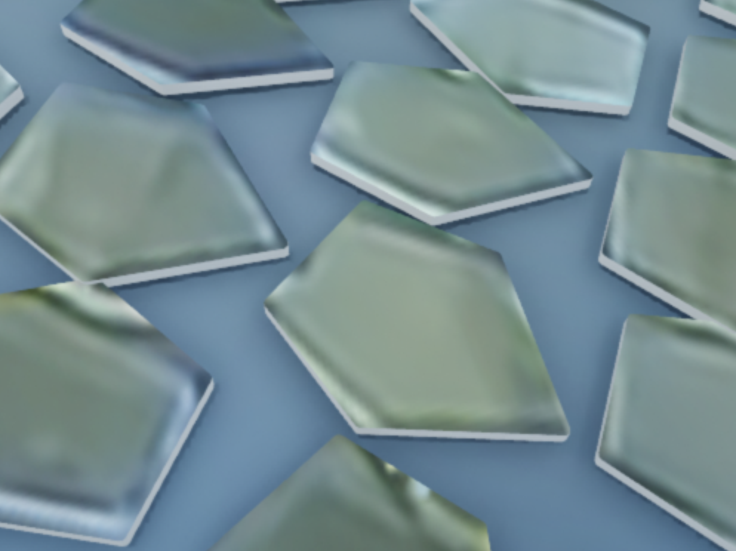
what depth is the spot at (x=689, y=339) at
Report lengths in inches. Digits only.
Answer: 6.3
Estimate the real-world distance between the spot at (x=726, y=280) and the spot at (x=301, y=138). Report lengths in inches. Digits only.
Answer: 3.5
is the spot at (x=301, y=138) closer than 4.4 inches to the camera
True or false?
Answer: False
